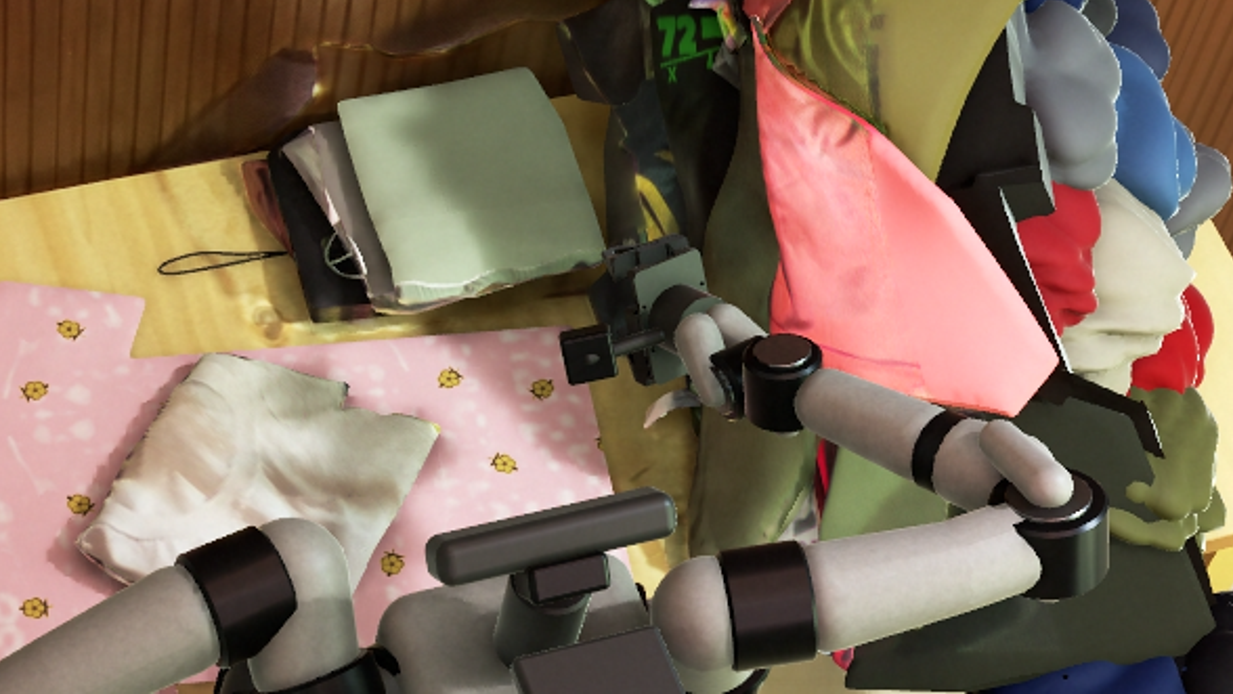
the folded cloth at (477,189) how wide -> 0.20m
Could you estimate how far the folded cloth at (477,189) is from the camera? -> 3.09m
